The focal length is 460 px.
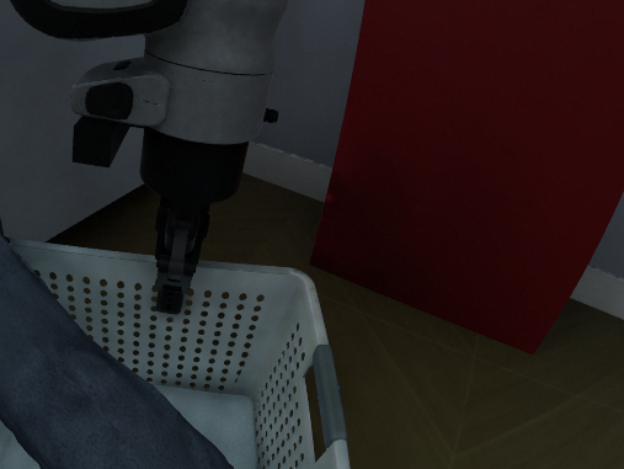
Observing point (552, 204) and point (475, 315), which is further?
point (475, 315)

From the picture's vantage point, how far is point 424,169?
63.9 cm

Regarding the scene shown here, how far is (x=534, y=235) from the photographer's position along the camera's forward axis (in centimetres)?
61.8

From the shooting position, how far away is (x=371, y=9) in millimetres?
561

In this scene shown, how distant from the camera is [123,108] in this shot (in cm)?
25.7

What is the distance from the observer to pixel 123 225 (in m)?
0.77

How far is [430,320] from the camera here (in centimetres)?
73.0

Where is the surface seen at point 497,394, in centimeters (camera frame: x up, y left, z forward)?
(-23.3, -28.0, 61.8)

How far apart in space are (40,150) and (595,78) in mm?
749

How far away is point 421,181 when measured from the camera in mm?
648

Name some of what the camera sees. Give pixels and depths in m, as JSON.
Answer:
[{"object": "blue-gray cloth", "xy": [41, 367], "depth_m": 0.239}]

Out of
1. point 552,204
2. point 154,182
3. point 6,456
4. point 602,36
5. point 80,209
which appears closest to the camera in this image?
point 154,182

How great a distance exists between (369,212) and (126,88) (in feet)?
1.63

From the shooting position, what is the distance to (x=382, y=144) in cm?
64.5

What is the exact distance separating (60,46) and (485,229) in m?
0.65

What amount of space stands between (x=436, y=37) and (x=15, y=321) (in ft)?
1.83

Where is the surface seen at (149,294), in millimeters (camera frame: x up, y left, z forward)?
(-54, 139, 380)

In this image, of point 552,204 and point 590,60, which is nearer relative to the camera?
point 590,60
